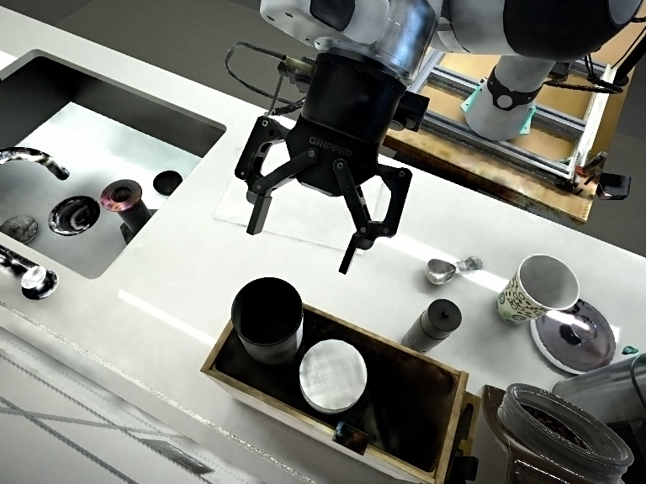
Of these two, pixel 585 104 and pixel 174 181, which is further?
pixel 585 104

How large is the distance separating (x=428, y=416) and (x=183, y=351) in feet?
1.256

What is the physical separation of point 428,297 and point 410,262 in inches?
2.78

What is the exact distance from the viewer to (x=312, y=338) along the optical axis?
1.348ft

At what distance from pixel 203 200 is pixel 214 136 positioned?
235 millimetres

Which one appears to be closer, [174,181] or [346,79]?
[346,79]

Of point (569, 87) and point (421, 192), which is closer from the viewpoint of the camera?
point (421, 192)

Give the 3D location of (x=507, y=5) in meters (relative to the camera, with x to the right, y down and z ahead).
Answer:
(0.132, -0.169, 0.271)

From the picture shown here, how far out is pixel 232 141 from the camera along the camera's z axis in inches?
31.67

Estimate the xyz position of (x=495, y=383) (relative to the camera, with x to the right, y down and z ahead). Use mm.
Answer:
(265, 218, 586)

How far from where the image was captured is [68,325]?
1.965ft

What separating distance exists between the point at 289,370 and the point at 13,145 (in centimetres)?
103.4

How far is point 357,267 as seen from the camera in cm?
67.2

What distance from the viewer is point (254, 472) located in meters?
0.425

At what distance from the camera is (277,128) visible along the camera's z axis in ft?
1.085

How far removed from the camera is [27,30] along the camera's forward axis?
955mm

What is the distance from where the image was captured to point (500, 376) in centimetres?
59.2
